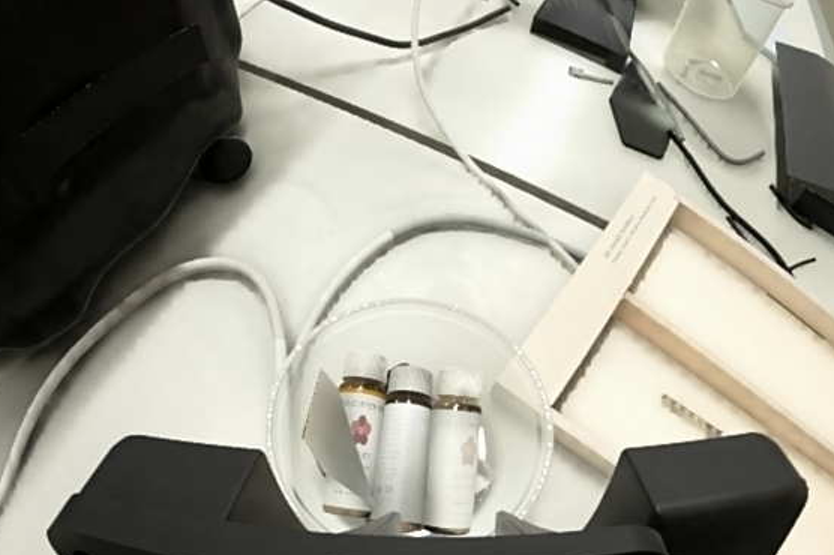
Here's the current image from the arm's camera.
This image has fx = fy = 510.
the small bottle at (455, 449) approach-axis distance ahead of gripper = 6.5 cm
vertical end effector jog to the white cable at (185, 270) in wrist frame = Up: 2.0 cm
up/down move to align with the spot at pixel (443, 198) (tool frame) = Up: 4.2 cm
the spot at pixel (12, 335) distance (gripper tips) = 28.0 cm
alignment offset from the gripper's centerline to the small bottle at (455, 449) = Right: 0.3 cm and down: 2.6 cm
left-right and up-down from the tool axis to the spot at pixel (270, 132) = Left: 13.9 cm and up: 8.9 cm
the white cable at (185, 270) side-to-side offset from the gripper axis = Left: 16.5 cm
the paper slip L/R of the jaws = Left
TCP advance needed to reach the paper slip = 5.7 cm
